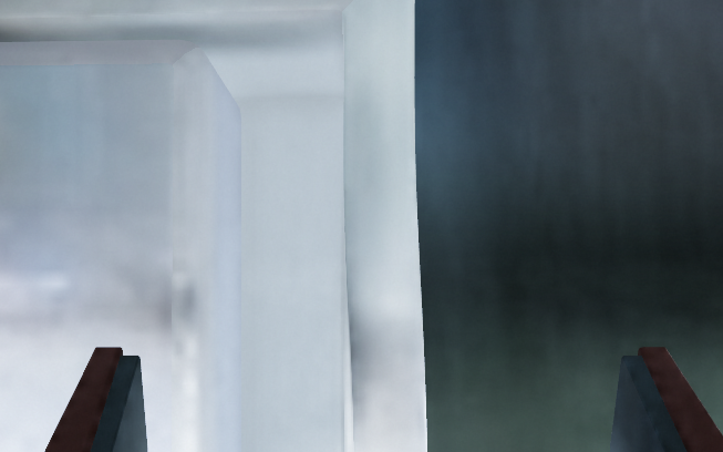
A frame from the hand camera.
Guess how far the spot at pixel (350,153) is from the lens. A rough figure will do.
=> 22 cm
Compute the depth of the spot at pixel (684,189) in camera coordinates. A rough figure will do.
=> 33 cm
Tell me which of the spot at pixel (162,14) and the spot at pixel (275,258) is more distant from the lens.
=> The spot at pixel (275,258)
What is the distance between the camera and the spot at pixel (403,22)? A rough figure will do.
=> 22 cm
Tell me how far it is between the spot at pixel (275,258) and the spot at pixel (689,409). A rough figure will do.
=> 17 cm
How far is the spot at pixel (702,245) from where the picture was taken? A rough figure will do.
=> 33 cm
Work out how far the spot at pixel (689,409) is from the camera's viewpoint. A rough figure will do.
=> 16 cm
